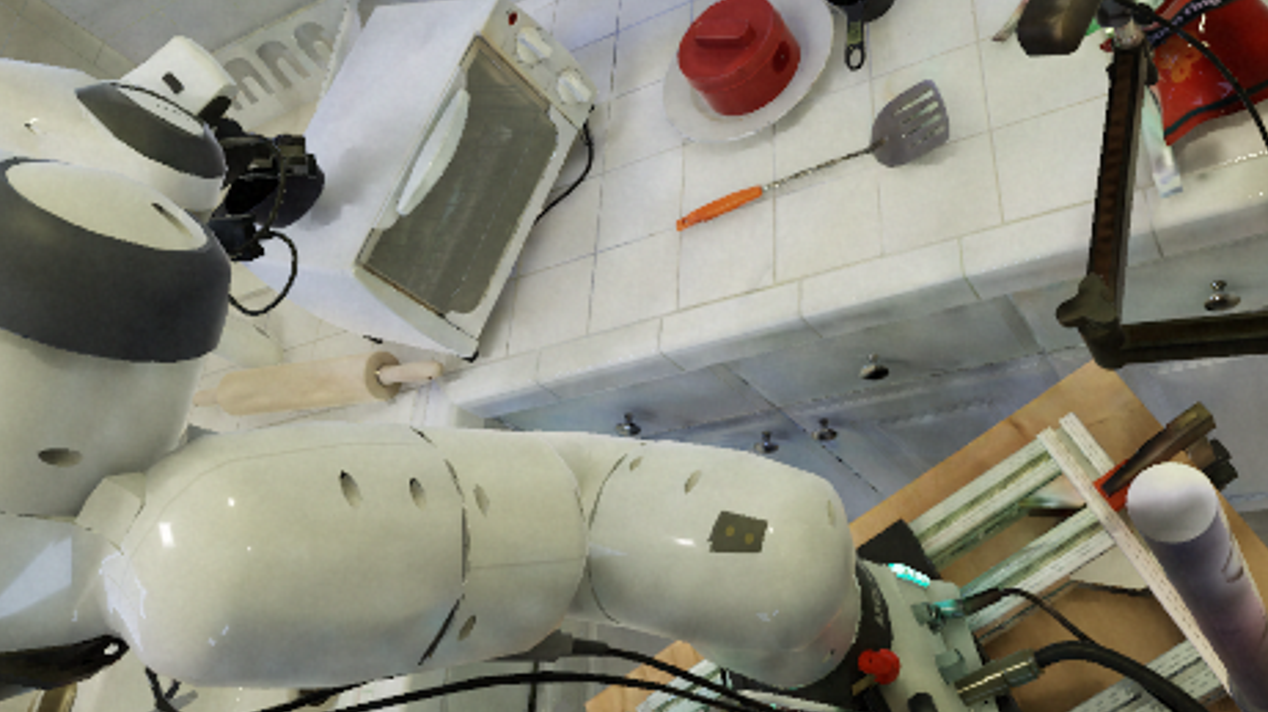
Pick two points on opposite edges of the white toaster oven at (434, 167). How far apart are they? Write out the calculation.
Real span ≈ 27.5 cm
Edge pixels: (316, 112), (535, 215)
Span in pixels = √((535 − 316)² + (215 − 112)²) = 242 px
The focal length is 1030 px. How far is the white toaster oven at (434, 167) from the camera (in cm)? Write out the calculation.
Distance from the camera = focal length × real span / span in pixels = 1030 × 27.5 / 242 = 117.0 cm
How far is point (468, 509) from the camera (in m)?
0.43
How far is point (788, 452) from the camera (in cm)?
129.3
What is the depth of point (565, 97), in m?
1.19
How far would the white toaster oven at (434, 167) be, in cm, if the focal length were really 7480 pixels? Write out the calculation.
Distance from the camera = focal length × real span / span in pixels = 7480 × 27.5 / 242 = 850.0 cm
